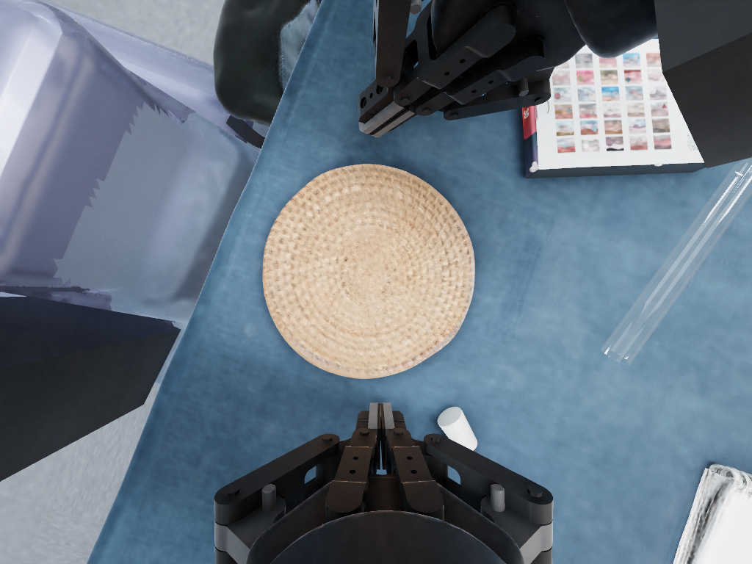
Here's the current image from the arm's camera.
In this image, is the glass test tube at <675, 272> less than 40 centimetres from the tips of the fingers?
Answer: yes
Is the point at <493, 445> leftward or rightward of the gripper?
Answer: right
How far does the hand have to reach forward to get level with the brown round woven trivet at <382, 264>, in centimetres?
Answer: 4 centimetres
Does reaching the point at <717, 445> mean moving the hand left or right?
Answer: right
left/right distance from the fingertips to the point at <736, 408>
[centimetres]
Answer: right 29 centimetres
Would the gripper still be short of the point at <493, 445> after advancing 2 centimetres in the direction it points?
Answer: yes
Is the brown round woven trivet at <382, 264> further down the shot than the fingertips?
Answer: no
